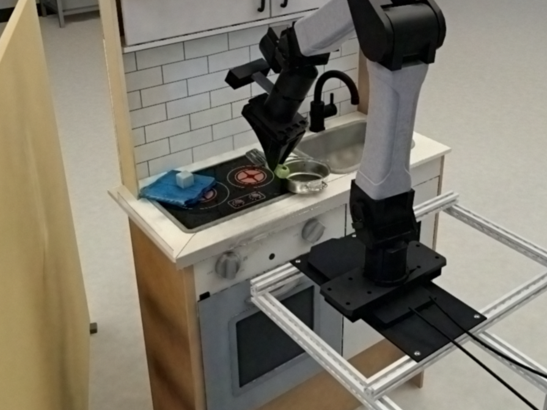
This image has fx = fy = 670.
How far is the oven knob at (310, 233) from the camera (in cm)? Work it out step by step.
True size ≈ 4.6 cm
Edges: (304, 240), (321, 222)
Apparent size = √((321 - 304)² + (240 - 222)²) = 25 px
Distance from the camera = focal length × true size / apparent size = 670 × 4.6 / 25 = 123.3 cm
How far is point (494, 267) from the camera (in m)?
2.16
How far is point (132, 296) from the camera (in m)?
2.05
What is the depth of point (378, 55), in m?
0.81
